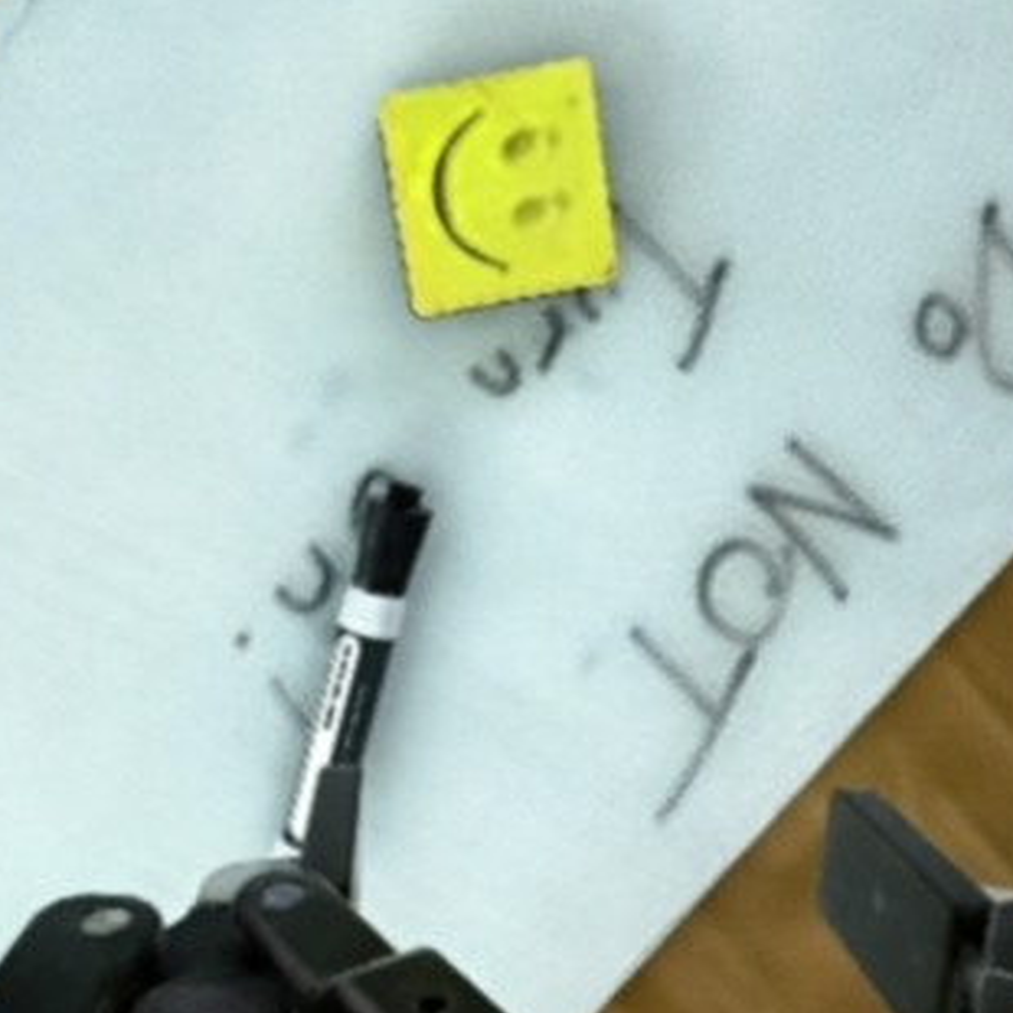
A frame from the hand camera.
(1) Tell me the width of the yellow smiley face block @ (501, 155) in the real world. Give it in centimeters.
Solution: 5.1 centimeters
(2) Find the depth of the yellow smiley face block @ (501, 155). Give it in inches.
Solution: 9.3 inches
